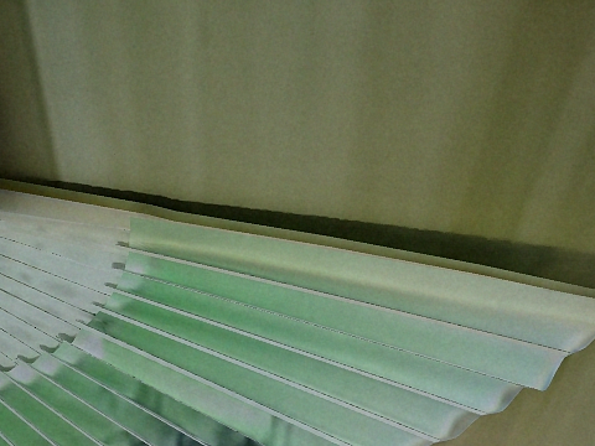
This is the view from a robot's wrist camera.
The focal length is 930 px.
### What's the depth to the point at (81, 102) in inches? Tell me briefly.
The depth is 7.4 inches.

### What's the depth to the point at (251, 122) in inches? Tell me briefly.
The depth is 7.4 inches.

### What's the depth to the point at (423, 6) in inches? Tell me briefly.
The depth is 6.5 inches.

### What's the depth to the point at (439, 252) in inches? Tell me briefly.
The depth is 8.4 inches.

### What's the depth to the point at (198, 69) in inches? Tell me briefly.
The depth is 7.1 inches.

